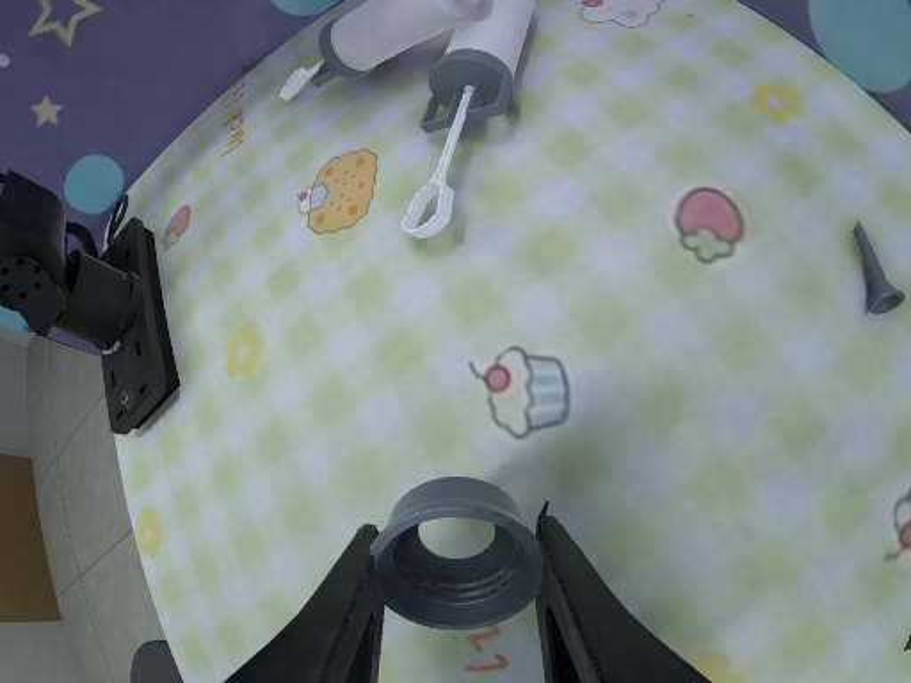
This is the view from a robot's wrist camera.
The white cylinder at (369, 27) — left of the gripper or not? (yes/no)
yes

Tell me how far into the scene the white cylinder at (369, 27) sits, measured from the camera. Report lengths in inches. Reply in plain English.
About 9.7 in.

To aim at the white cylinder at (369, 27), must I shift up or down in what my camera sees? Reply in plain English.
In the picture, up.

